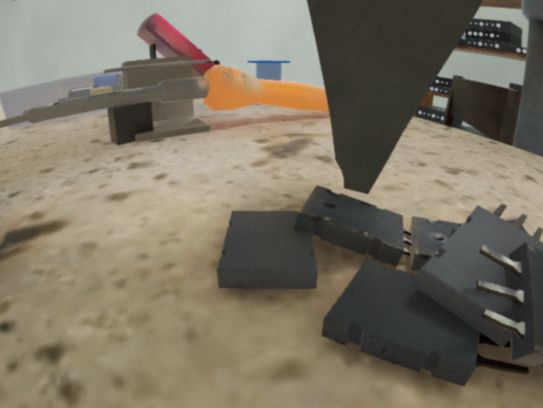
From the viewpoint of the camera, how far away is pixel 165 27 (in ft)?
1.419

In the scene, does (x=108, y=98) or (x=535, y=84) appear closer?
(x=108, y=98)

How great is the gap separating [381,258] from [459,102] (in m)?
0.829

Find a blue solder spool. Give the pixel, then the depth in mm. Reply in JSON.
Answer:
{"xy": [265, 68], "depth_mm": 291}

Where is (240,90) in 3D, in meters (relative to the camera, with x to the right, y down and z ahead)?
(-0.020, -0.071, 0.198)

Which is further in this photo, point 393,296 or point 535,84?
point 535,84

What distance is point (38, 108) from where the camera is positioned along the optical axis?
144 mm

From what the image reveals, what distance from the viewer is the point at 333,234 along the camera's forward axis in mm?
73

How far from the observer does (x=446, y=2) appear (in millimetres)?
31

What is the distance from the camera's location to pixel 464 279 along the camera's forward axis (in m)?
0.047

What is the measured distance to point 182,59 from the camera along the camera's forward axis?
0.675ft

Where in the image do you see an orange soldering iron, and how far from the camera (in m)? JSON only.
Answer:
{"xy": [237, 91], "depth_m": 0.197}

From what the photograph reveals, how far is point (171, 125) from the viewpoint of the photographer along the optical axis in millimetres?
199

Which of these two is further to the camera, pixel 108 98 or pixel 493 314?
pixel 108 98

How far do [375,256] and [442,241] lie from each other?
0.018 metres

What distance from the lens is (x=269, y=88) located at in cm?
21.3

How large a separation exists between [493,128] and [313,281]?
636mm

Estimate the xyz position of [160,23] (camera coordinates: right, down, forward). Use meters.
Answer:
(-0.170, -0.268, 0.426)

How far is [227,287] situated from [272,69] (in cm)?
26.9
